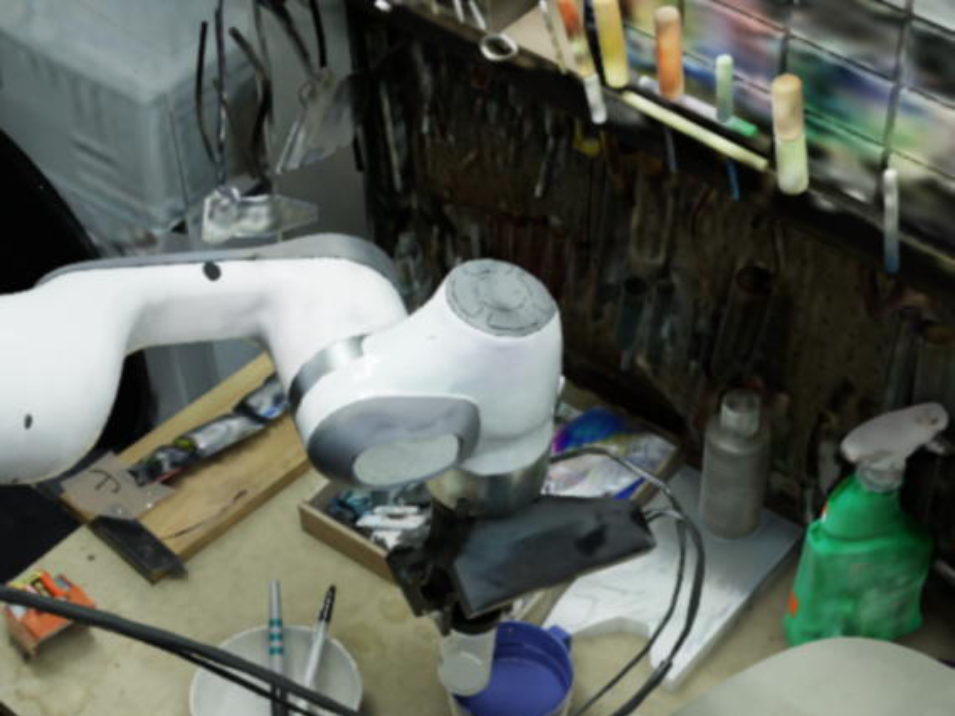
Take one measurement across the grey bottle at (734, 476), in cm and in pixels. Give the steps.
True span ≈ 5.5 cm
Edges: (702, 474), (766, 479)
Span in the image = √((766 - 702)² + (479 - 474)²) = 64 px
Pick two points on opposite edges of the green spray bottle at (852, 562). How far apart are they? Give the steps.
True span ≈ 11.0 cm
Edges: (802, 555), (926, 574)
Span in the image = √((926 - 802)² + (574 - 555)²) = 125 px
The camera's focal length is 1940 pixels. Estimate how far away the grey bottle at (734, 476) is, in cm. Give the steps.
Depth = focal length · true span / span in the image = 1940 · 5.5 / 64 = 166.7 cm
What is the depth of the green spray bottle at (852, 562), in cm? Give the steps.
Depth = focal length · true span / span in the image = 1940 · 11.0 / 125 = 170.7 cm
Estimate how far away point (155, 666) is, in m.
1.702
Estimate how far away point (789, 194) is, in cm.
118.7
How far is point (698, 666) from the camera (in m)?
1.669
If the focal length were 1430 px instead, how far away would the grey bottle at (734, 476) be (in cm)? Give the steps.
Depth = focal length · true span / span in the image = 1430 · 5.5 / 64 = 122.9 cm
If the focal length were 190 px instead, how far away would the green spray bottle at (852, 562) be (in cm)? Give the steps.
Depth = focal length · true span / span in the image = 190 · 11.0 / 125 = 16.7 cm
